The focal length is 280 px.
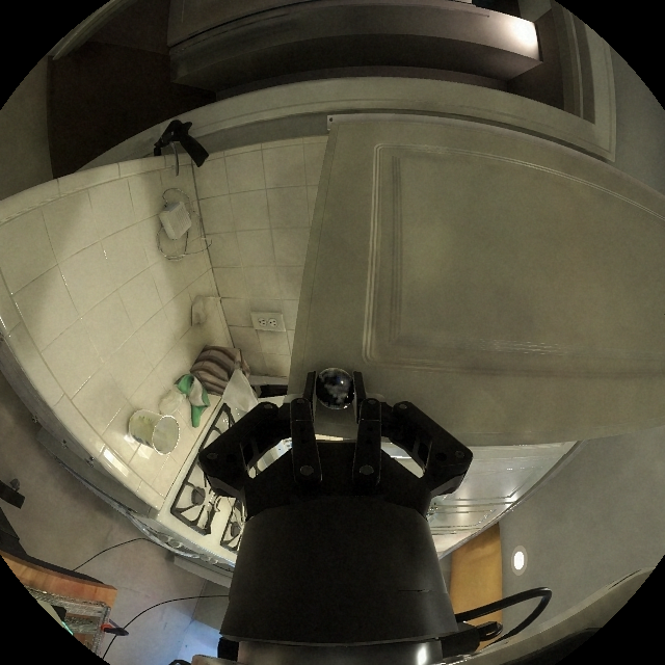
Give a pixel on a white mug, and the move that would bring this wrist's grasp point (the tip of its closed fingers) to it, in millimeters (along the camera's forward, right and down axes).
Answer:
(163, 429), offset (335, -402, 192)

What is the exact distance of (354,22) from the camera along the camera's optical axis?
0.83m

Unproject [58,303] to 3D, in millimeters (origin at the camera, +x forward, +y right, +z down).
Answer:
(311, -480, -50)

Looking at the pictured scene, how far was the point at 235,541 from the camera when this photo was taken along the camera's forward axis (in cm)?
96.8

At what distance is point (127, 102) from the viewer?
889mm

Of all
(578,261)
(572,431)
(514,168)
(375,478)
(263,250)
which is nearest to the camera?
(375,478)

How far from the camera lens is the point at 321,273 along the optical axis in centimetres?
23.8

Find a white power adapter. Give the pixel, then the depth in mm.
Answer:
(173, 223), 560 mm

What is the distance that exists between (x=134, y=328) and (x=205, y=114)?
0.58 meters

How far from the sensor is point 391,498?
97mm

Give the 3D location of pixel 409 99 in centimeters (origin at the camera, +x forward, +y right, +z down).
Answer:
(44.7, 17.5, -52.6)

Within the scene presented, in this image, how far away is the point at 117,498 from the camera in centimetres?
54.2

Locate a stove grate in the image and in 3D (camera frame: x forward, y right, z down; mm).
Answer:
[174,508], at (595, -462, 514)

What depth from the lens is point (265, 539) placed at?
2.49 inches

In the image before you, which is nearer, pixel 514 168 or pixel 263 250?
pixel 514 168

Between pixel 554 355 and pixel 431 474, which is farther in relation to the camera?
pixel 554 355

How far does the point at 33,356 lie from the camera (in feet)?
0.85

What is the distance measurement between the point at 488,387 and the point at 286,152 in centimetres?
66.0

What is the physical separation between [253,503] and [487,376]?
0.618 ft

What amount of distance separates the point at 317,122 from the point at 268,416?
662 millimetres
